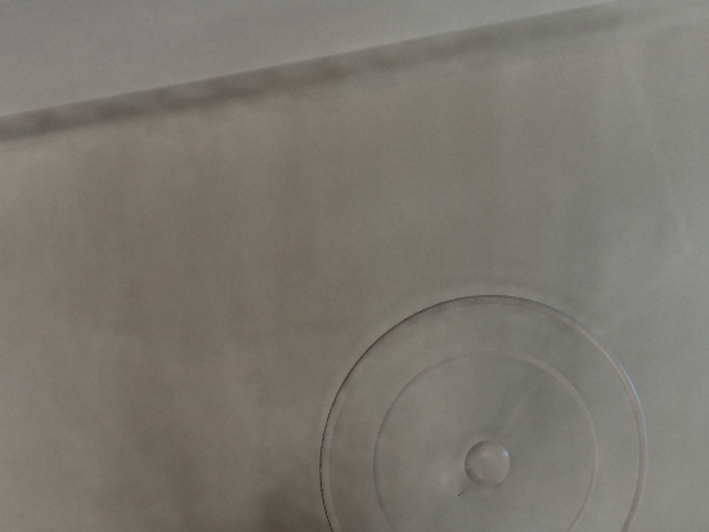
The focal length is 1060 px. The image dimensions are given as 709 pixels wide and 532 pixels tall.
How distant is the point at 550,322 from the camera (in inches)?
6.91

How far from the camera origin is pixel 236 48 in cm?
14.4

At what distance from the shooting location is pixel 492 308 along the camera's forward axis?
174 millimetres

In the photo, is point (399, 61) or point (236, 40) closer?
point (236, 40)

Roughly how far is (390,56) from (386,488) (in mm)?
70

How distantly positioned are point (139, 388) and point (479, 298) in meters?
0.057

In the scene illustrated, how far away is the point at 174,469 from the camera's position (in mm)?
167

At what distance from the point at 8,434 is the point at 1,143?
0.045 metres

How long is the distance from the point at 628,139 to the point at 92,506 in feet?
0.347

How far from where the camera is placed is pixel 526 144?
0.174 metres

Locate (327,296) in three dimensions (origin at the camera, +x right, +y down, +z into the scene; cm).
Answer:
(-0.4, 0.5, 17.0)

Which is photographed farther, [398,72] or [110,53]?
[398,72]

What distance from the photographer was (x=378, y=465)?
0.172 meters

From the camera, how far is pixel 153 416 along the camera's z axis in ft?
0.547

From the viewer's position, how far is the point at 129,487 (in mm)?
166

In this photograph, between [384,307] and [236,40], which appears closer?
[236,40]

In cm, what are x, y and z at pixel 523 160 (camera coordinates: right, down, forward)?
(2.8, -1.7, 17.4)

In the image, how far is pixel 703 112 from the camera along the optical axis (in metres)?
0.178

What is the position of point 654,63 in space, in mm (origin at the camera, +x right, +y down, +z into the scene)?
(50, -33, 176)

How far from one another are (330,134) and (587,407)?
0.205 ft
